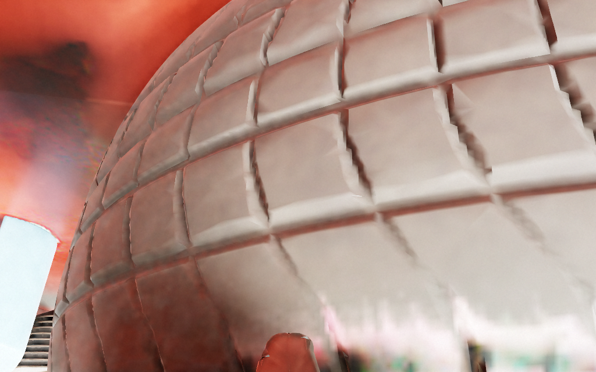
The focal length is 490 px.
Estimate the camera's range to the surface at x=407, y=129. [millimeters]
134 mm.
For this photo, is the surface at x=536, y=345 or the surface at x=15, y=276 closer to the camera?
The surface at x=536, y=345.
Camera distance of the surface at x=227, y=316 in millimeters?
142 mm.
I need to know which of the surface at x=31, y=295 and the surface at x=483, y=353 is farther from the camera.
The surface at x=31, y=295.
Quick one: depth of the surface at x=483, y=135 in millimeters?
125 mm.
